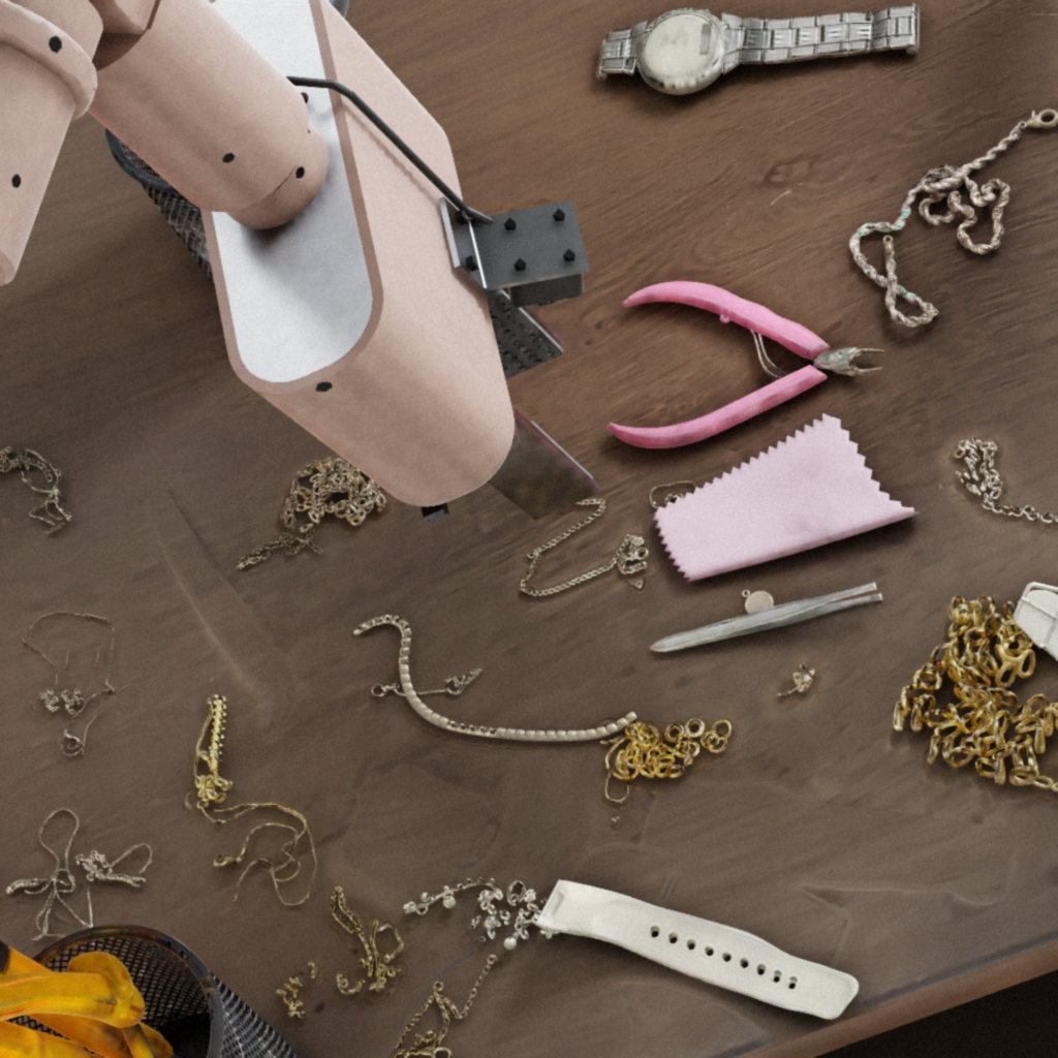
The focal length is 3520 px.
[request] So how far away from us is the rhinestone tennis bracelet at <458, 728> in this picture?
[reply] about 1.29 metres
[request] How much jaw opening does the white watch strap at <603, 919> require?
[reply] about 0.02 metres
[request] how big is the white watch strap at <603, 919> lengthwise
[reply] about 0.12 metres
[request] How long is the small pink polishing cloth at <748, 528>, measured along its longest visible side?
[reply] about 0.08 metres
